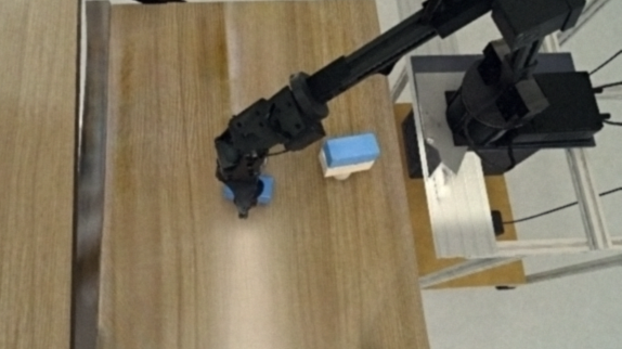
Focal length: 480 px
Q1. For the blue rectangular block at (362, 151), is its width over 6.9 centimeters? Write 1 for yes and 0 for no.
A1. 0

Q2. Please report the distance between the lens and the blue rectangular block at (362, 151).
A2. 57.4 centimeters

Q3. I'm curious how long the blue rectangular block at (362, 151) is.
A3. 6.5 centimeters

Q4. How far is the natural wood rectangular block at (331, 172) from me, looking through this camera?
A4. 61.2 centimeters

